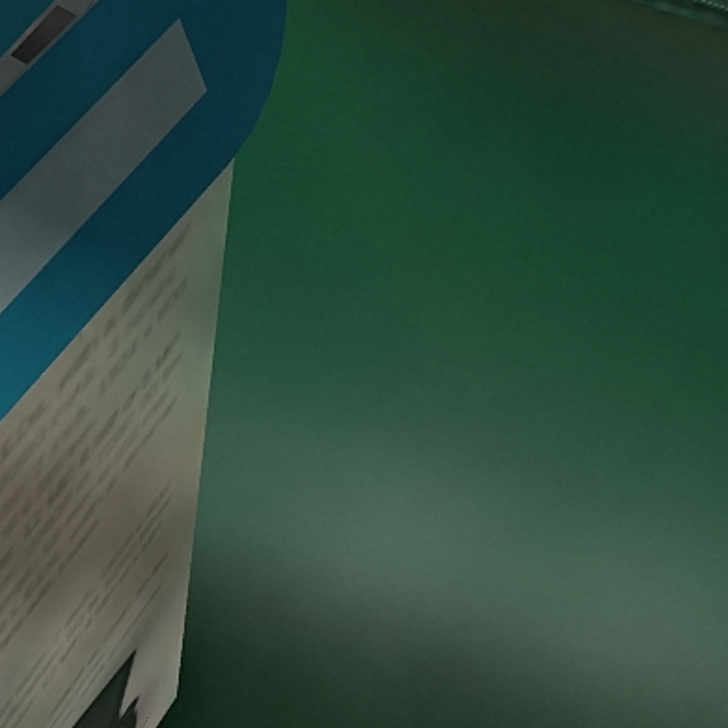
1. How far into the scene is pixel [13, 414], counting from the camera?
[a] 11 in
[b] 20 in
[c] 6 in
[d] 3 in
[c] 6 in
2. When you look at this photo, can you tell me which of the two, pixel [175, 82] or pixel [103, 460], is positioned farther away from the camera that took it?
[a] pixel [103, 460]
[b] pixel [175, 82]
[a] pixel [103, 460]
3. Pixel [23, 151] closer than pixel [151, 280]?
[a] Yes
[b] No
[a] Yes
